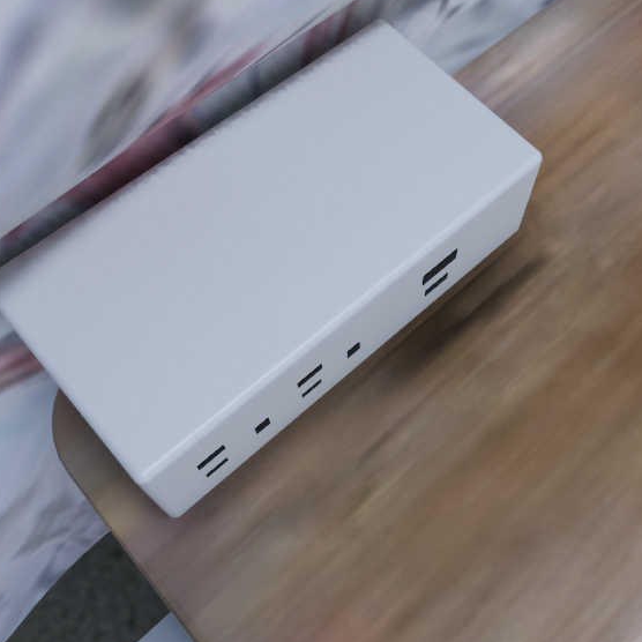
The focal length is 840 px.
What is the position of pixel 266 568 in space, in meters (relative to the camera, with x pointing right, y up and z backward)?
(-0.014, -0.065, -0.227)

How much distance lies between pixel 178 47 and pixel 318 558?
5.67 inches

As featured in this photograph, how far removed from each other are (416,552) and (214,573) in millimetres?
53

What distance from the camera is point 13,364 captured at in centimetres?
26.5

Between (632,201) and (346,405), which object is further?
(632,201)

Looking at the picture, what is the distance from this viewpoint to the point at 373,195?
0.220 m

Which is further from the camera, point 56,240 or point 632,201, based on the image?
point 632,201

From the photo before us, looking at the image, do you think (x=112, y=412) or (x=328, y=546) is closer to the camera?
(x=112, y=412)

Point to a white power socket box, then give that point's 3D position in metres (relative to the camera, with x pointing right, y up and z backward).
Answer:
(247, 210), at (-0.019, 0.029, -0.219)

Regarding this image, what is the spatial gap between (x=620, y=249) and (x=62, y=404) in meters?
0.175

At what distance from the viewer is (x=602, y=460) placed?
234mm

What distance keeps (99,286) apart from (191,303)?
0.075 feet

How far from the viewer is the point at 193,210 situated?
8.66 inches

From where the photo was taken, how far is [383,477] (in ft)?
0.772

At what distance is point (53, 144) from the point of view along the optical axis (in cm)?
12.3

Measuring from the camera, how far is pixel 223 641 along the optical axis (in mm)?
221

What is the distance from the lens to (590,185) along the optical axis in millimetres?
271

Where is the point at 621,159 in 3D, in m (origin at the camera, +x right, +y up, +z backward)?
(0.103, 0.055, -0.275)
